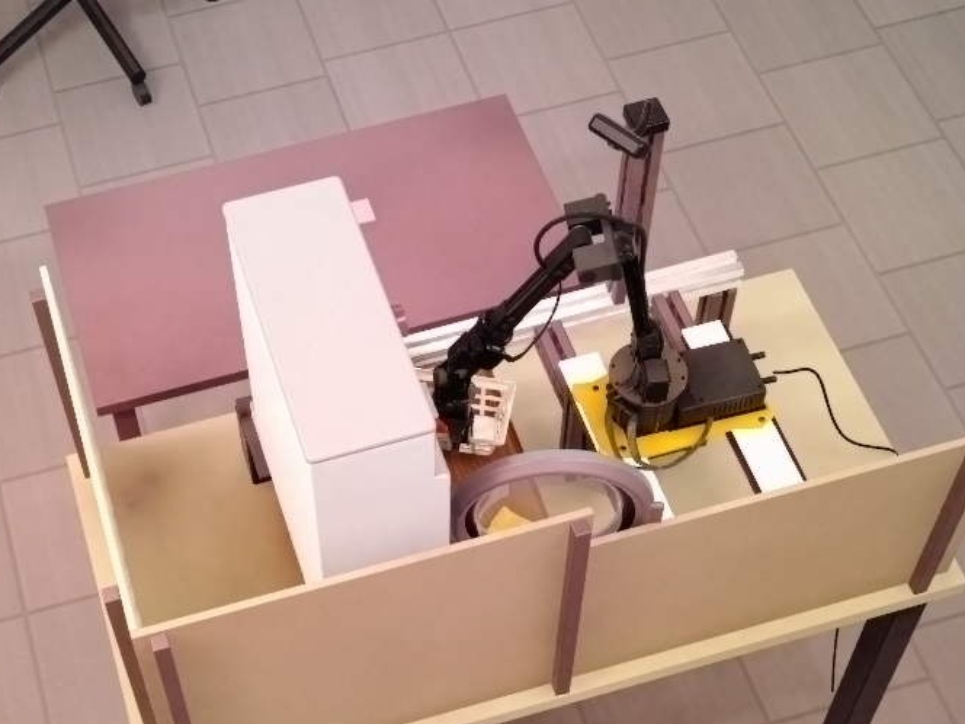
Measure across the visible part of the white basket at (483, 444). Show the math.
Actual size ≈ 10.3 cm
Edges: (481, 454), (494, 379)
Apparent size = sqrt((494 - 481)^2 + (454 - 379)^2) = 76 px
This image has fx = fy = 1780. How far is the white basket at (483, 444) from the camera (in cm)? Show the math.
Distance = focal length * actual size / apparent size = 1780 * 10.3 / 76 = 241.2 cm
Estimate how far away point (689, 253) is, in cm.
370.3
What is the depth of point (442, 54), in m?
4.062
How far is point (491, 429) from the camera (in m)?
2.411
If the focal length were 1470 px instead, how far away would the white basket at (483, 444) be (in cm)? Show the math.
Distance = focal length * actual size / apparent size = 1470 * 10.3 / 76 = 199.2 cm
